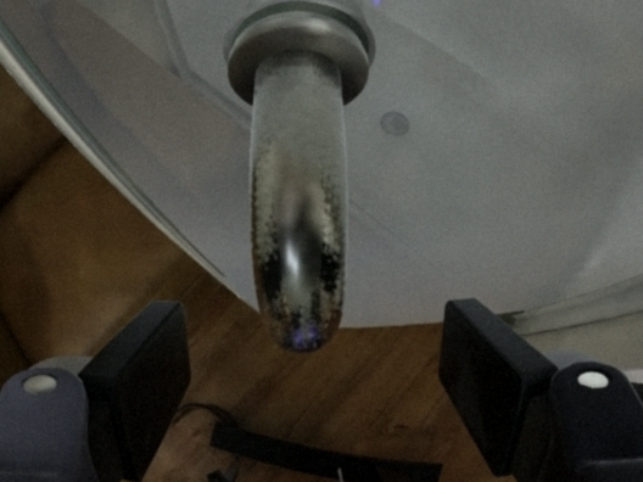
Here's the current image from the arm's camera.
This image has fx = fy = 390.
Operator: Gripper needs to face the point at (54,111). What's the shift across and up/down?
(A) right by 8 centimetres, up by 6 centimetres (B) right by 8 centimetres, down by 6 centimetres (C) left by 8 centimetres, down by 6 centimetres (D) left by 8 centimetres, up by 6 centimetres
Robot: (D) left by 8 centimetres, up by 6 centimetres
Operator: how far in front of the tool tip is the point at (54,111), along the approach
(A) 2 centimetres (B) 4 centimetres
Robot: (A) 2 centimetres
